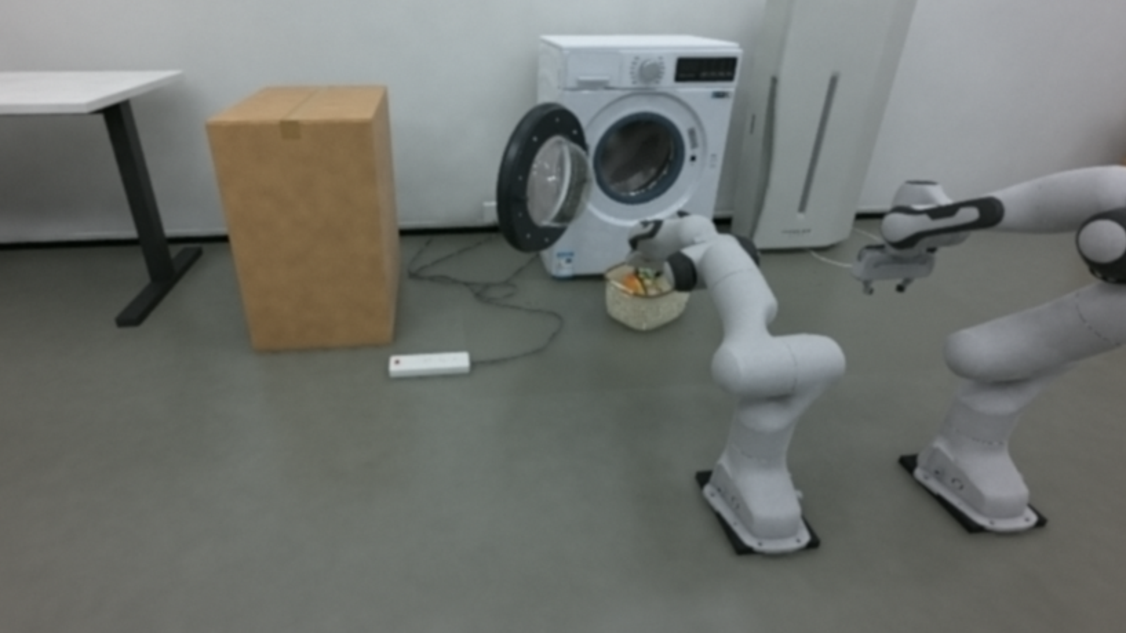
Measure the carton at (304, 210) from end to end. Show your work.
Physical span ~ 86.0 cm
Edge pixels: (294, 85), (315, 348)
Span in pixels = sqrt((315 - 294)**2 + (348 - 85)**2) = 264 px
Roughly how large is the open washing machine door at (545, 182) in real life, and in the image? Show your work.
Physical span ~ 46.2 cm
Edge pixels: (545, 102), (545, 249)
Span in pixels = 249 - 102 = 147 px
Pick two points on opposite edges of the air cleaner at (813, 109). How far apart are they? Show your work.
Physical span ~ 53.2 cm
Edge pixels: (749, 97), (881, 122)
Span in pixels = sqrt((881 - 749)**2 + (122 - 97)**2) = 134 px
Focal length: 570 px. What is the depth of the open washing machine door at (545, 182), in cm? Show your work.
Depth = focal length * physical span / span in pixels = 570 * 46.2 / 147 = 179.1 cm
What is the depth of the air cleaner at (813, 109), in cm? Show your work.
Depth = focal length * physical span / span in pixels = 570 * 53.2 / 134 = 226.3 cm
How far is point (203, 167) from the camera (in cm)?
239.5
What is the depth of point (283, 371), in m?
1.68
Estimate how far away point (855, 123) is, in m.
2.21
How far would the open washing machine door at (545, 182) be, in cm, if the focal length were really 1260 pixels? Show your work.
Depth = focal length * physical span / span in pixels = 1260 * 46.2 / 147 = 396.0 cm
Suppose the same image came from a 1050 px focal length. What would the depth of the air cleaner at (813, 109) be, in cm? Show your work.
Depth = focal length * physical span / span in pixels = 1050 * 53.2 / 134 = 416.9 cm
